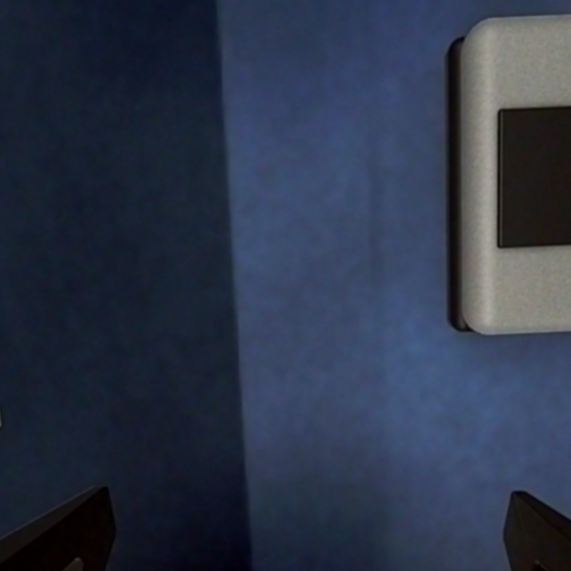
What's the distance to the point at (44,279) from the camera position? Round it.

99 cm

Can you tell how far the point at (202,291) is from the camera? Round it.

97 cm

Work out how far the point at (180,318) is from the camera's viewpoint. Round it.

97 cm

Quick check: how far is the point at (202,291) from the point at (549,389)? Round it.

71 cm

Judge whether the point at (448,500) lies more than 50 cm away from the camera.

Yes

